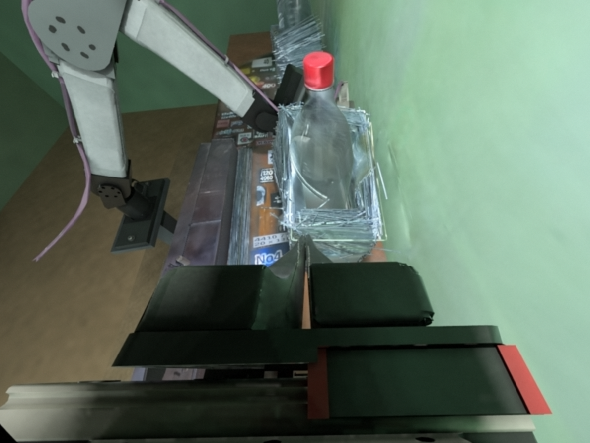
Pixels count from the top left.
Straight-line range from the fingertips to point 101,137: 17.6in.
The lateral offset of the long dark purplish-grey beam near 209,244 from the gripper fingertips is 8.2in to the left.
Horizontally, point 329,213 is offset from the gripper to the right.
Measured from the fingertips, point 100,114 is 16.8in away.
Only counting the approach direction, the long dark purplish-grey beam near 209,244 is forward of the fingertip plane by 5.4in.
